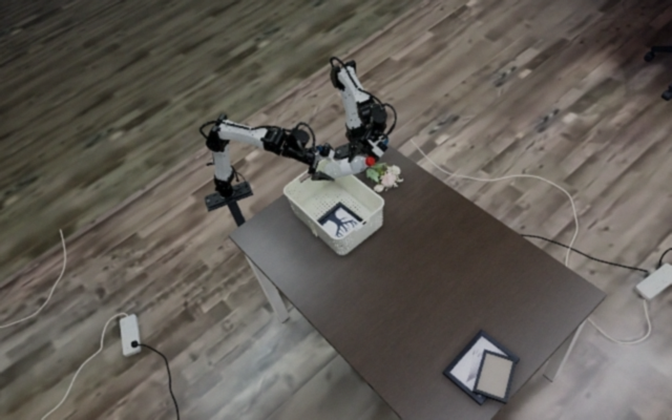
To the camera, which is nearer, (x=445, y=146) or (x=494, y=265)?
(x=494, y=265)

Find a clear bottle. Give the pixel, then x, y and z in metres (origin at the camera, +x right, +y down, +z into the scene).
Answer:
(340, 165), at (0.017, -0.164, 1.967)

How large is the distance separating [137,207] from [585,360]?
273.5cm

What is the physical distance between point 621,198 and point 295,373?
2.01 meters

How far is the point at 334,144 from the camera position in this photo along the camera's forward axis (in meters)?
3.55

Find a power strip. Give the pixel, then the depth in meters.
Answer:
[133, 340], 2.848 meters

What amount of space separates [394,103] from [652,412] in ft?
7.68

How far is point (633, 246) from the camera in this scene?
2784 mm

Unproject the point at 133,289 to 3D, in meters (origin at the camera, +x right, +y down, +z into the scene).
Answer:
(-1.166, 0.457, 3.087)

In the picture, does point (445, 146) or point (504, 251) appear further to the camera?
point (445, 146)

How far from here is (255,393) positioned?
8.554 ft

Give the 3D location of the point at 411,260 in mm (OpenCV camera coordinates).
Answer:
(287, 195, 2048)

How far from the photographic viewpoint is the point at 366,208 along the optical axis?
87.49 inches

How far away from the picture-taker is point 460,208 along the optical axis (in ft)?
7.10

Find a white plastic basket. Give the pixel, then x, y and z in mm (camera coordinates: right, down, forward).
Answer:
(368, 202), at (130, -32, 2178)

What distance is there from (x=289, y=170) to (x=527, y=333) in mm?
2029

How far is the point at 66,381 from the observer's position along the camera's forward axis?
279.5cm

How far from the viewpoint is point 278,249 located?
2.17 metres

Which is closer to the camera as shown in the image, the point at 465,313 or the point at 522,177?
the point at 465,313

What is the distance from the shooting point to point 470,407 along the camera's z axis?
1.69 meters
